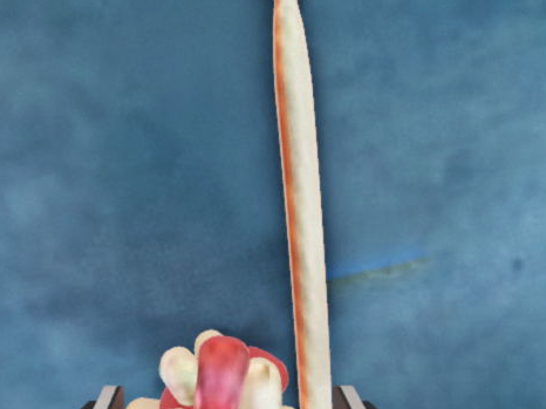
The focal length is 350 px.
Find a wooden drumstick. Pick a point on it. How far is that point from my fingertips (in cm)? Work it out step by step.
Where the fingertips would meet: at (228, 395), depth ≈ 15.0 cm
Wooden drumstick: at (315, 362), depth ≈ 16.0 cm
Ahead = object depth − fingertip depth = 16.0 − 15.0 = 1.0 cm
Right of the fingertips ≈ 4.0 cm
Down from the fingertips ≈ -0.9 cm
Distance = √(ahead² + right² + down²) = √(1.0² + 4.0² + (-0.9)²) = 4.2 cm
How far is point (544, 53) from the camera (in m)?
0.16
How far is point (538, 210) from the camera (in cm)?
16.9
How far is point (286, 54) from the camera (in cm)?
14.5
